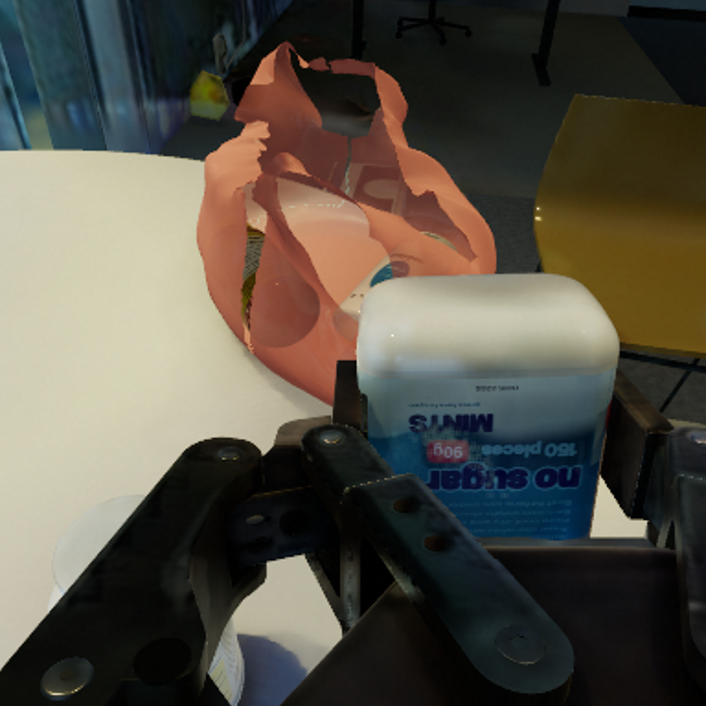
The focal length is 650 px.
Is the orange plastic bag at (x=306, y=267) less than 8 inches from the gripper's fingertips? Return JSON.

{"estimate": true}

